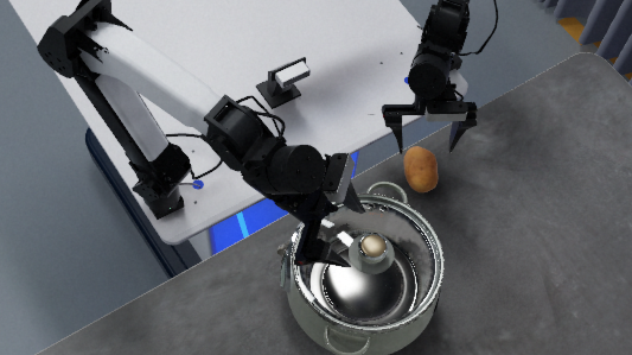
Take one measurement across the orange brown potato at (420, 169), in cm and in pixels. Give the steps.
Actual span ≈ 8.4 cm
Edge pixels: (420, 147), (420, 192)
Span in the image = 192 − 147 = 45 px
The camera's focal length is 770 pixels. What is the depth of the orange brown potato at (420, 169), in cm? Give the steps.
Depth = focal length × actual span / span in the image = 770 × 8.4 / 45 = 143.7 cm
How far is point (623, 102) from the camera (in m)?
1.60
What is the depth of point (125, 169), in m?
1.35
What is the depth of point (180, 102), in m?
0.96
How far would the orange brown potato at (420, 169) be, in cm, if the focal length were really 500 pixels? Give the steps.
Depth = focal length × actual span / span in the image = 500 × 8.4 / 45 = 93.3 cm
